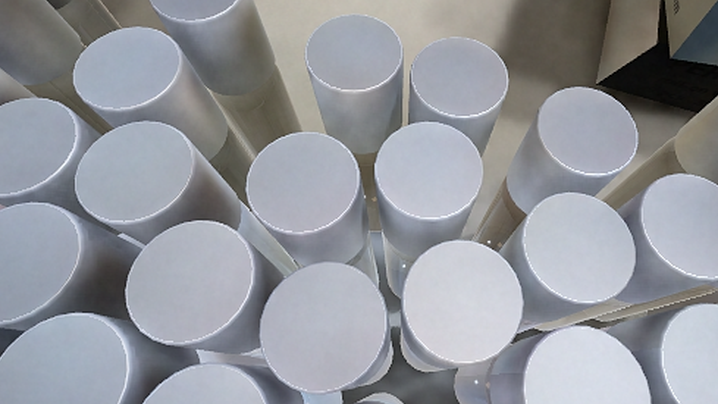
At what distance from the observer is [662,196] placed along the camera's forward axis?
0.07m

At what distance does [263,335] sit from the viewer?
64 mm

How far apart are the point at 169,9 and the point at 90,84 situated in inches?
0.75

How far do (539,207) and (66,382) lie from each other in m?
0.07

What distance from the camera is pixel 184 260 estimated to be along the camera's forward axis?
6.9cm

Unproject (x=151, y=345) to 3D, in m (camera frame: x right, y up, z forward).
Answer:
(-0.029, -0.021, 0.072)

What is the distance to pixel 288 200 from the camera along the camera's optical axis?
71 millimetres

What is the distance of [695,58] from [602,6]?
0.07m

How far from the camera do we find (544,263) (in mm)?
64

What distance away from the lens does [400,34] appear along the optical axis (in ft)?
0.60

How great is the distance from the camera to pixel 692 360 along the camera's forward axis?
0.188 feet

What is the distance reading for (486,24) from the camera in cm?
18.3

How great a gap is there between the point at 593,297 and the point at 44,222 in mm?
80

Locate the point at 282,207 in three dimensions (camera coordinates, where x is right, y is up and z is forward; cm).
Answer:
(-1.1, -0.1, 7.1)

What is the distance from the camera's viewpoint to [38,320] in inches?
2.79

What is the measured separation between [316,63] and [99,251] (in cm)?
4.5

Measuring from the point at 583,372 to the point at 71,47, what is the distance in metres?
0.12

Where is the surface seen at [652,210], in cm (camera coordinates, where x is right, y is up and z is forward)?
(4.6, -0.1, 6.5)
